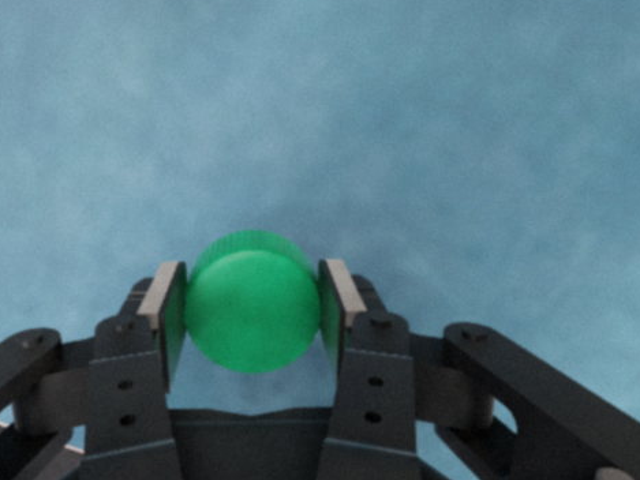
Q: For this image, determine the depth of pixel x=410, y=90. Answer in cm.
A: Estimated at 23.3 centimetres.
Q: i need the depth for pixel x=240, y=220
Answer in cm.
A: It's roughly 24.4 centimetres from the lens.
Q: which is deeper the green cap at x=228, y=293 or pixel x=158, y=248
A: Pixel x=158, y=248 lies farther out.
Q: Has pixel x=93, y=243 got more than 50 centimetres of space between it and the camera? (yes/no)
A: No.
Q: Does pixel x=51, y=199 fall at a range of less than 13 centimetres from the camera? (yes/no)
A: No.
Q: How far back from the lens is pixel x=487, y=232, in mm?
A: The depth is 262 millimetres.
